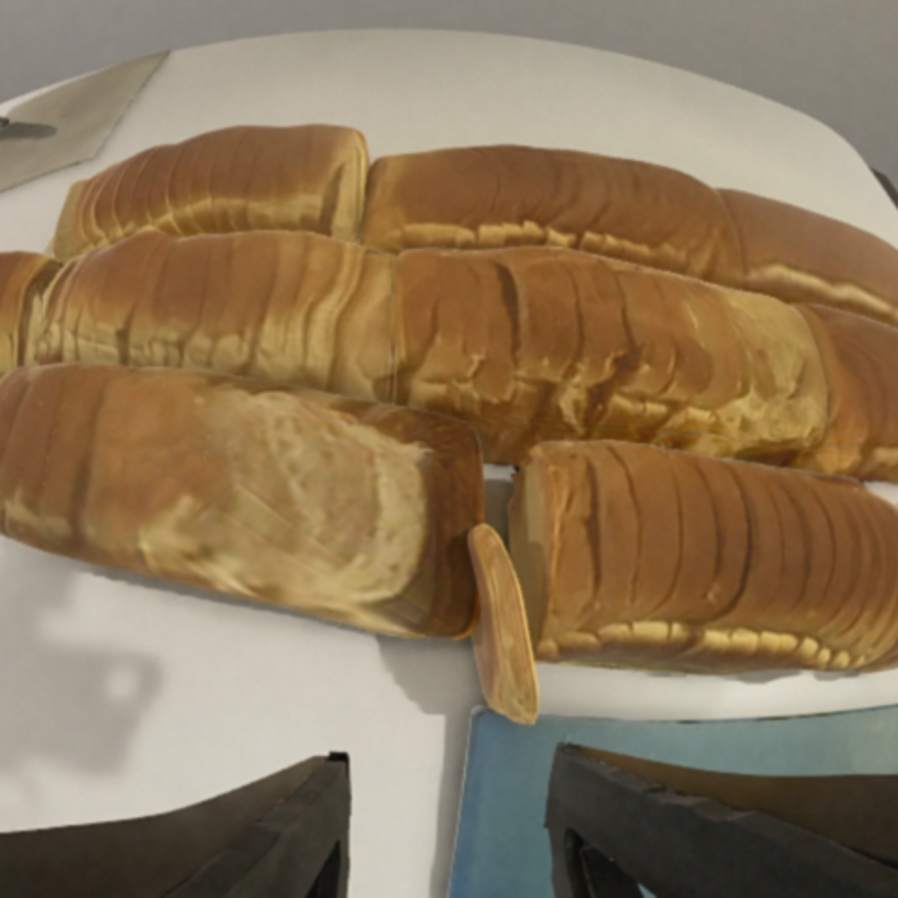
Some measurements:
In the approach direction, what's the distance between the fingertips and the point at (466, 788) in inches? 6.3
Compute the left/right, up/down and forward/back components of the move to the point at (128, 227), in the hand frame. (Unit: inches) 8.9 to the left; 8.9 up; 10.2 forward
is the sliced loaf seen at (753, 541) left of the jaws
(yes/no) no
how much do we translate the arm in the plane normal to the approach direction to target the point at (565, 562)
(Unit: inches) 2.3 to the right; 0.2 up
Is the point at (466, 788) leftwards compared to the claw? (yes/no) no
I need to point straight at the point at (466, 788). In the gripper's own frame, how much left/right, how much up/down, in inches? 0.8 to the right; 4.7 down
